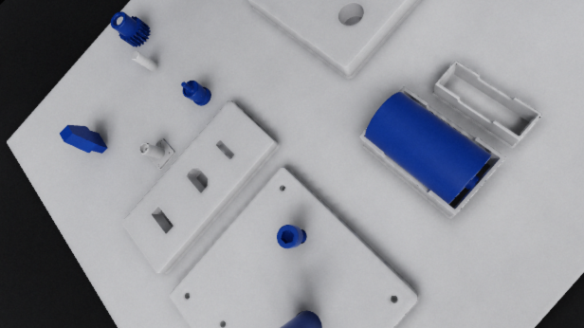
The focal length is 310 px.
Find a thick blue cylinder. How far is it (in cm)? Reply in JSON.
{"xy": [396, 124], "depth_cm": 15.9}
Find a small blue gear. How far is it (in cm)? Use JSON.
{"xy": [134, 26], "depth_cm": 25.2}
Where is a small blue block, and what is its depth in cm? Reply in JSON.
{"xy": [90, 142], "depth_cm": 23.3}
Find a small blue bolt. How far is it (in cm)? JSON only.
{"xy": [297, 236], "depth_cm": 16.5}
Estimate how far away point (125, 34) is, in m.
0.252
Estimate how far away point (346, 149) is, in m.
0.197
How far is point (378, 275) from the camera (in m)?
0.168
